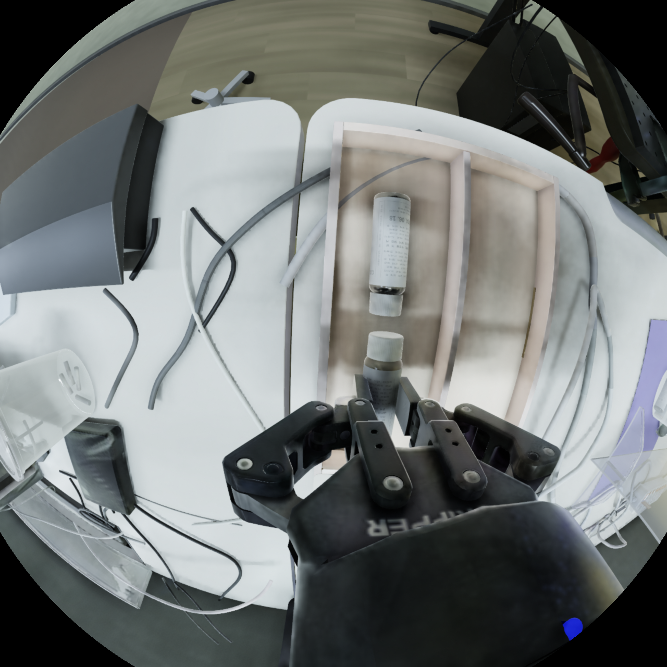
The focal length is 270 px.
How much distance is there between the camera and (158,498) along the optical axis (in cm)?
25.0

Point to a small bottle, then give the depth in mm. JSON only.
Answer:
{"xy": [384, 227], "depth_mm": 150}

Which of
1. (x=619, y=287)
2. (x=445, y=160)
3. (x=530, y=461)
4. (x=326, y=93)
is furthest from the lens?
(x=326, y=93)

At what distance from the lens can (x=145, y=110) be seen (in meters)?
0.120

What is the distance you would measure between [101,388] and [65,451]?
0.228 meters

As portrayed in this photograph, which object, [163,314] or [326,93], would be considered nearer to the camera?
[163,314]

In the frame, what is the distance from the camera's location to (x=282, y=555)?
26.3cm

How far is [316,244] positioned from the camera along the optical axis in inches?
7.21

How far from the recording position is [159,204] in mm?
176

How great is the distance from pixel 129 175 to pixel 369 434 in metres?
0.230

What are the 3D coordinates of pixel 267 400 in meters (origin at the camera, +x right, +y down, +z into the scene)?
(-0.055, 0.055, 0.210)

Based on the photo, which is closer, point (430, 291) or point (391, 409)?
point (391, 409)

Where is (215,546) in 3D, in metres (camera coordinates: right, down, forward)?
(-0.166, 0.302, 0.267)

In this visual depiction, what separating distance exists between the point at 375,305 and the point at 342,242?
5.0 cm

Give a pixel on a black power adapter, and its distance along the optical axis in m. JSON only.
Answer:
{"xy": [108, 471], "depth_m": 0.213}

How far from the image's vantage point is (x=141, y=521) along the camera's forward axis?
10.63 inches

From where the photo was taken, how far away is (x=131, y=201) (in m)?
0.151

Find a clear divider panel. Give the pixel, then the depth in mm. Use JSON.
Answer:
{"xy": [592, 491], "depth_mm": 220}

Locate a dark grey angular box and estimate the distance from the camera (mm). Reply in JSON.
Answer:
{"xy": [64, 199], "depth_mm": 122}

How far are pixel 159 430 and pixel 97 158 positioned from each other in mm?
259

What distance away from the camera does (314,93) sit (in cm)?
73.2

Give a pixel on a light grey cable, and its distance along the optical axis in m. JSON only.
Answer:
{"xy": [576, 419], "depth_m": 0.205}
